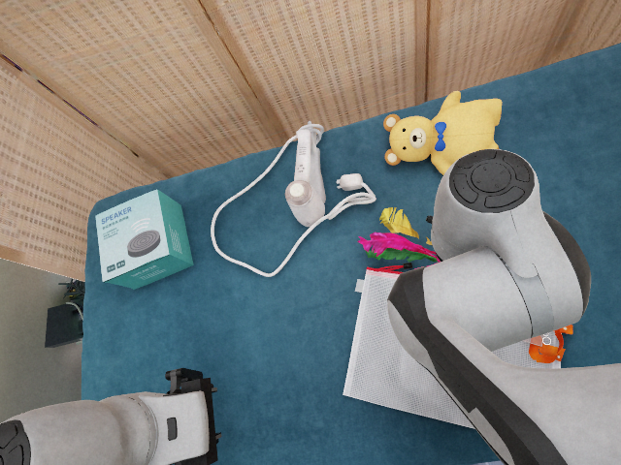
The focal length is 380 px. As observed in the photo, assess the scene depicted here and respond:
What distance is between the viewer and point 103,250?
0.830 meters

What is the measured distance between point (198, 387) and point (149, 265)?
1.438ft

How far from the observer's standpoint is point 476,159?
345 mm

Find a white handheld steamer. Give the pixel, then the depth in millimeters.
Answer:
(310, 199), 747 millimeters

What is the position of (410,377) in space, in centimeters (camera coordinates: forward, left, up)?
(68.0, -18.1, -26.1)

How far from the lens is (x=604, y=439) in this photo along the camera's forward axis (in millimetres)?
167

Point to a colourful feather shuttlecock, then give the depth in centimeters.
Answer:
[380, 248], 71.8 centimeters

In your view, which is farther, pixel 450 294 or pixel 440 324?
pixel 450 294

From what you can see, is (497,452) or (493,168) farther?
(493,168)

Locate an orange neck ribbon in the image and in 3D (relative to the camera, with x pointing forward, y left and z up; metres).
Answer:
(553, 354), at (0.632, -0.407, -0.204)

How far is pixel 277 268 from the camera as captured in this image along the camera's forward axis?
2.652 feet

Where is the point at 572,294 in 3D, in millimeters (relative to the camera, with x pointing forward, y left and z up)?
(321, -223, -53)

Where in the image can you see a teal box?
(142, 233)

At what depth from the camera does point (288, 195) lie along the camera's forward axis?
0.749 metres

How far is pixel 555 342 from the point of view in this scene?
0.644m

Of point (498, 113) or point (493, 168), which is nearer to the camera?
point (493, 168)

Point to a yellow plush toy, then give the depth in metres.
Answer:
(452, 126), 0.715 metres

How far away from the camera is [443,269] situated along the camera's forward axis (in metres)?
0.360

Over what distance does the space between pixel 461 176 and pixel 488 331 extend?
5.48 inches

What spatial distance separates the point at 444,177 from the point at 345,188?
460mm

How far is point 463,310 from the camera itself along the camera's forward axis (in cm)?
33.2

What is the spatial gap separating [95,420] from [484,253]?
38.6 centimetres
